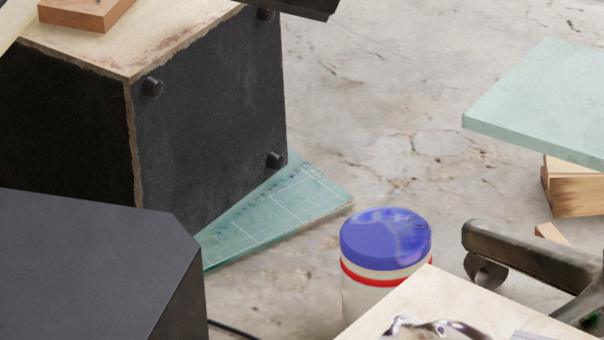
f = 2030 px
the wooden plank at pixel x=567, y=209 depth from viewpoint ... 305 cm
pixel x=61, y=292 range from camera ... 256 cm
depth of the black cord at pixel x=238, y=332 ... 285 cm
